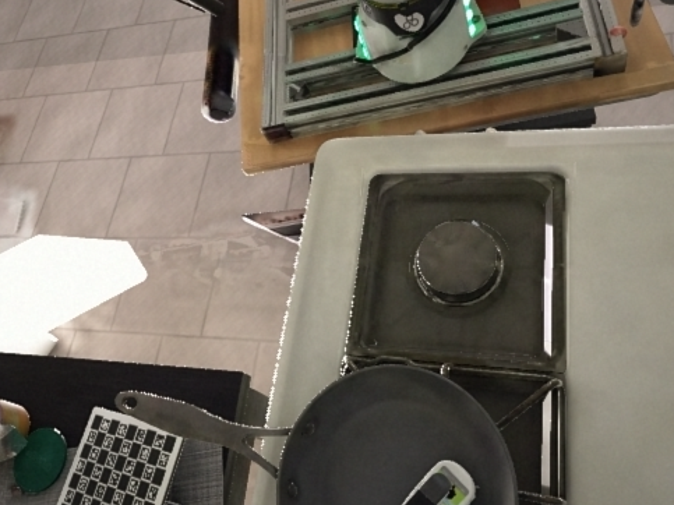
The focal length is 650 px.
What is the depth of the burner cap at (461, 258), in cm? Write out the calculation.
Real size ~ 8.3 cm
Edge pixels: (417, 258), (496, 258)
Size in pixels = 496 - 417 = 79 px
Depth = focal length * real size / size in pixels = 650 * 8.3 / 79 = 68.3 cm
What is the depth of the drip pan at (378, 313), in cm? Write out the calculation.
Real size ~ 22.2 cm
Edge pixels: (356, 272), (566, 272)
Size in pixels = 566 - 356 = 210 px
Depth = focal length * real size / size in pixels = 650 * 22.2 / 210 = 68.7 cm
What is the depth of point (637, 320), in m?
0.617
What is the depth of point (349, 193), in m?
0.782
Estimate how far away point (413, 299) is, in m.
0.719
